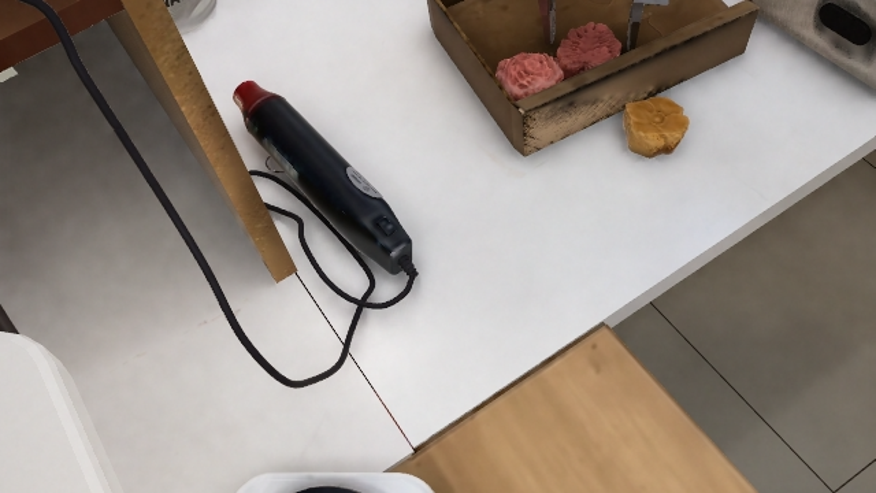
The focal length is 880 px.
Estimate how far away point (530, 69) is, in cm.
73.0
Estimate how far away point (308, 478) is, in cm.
57.0
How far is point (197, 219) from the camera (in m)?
0.760
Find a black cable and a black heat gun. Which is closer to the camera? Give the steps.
Black cable: at (255, 355), depth ≈ 50.0 cm
Black heat gun: at (267, 111), depth ≈ 74.3 cm
Comparison: 50.0 < 74.3
Closer to the camera: black cable
